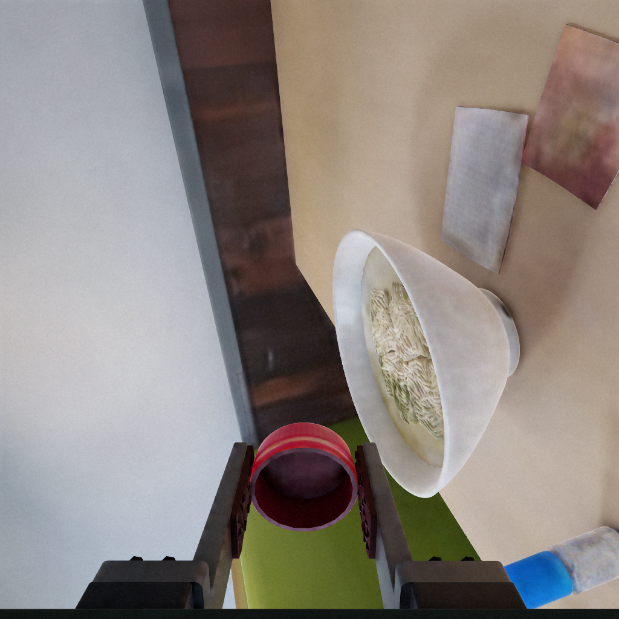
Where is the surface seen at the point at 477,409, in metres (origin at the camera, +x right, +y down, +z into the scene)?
(0.101, 0.060, 0.262)

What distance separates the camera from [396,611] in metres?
0.089

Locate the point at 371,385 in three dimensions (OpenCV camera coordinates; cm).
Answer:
(6.1, 7.5, 42.9)

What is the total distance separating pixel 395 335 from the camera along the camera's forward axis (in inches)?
13.67

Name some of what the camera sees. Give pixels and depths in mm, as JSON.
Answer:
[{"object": "white bowl", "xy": [471, 378], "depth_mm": 256}, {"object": "light grey square", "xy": [480, 162], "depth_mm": 325}, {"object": "small bottle", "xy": [595, 557], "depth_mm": 262}]

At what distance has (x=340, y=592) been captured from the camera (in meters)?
0.945

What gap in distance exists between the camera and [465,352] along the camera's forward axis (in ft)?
0.844

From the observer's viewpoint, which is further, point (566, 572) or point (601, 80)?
point (566, 572)

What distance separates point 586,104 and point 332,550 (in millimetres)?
1045

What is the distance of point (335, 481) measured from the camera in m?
0.181

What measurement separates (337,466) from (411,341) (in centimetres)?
16.0

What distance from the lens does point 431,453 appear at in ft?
1.099

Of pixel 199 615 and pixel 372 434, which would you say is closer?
pixel 199 615

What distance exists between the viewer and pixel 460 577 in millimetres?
100

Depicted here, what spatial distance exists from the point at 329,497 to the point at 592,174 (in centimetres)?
21.8

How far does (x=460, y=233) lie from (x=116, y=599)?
1.139ft

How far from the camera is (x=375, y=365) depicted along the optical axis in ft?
1.380

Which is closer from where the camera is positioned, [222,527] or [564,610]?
[564,610]
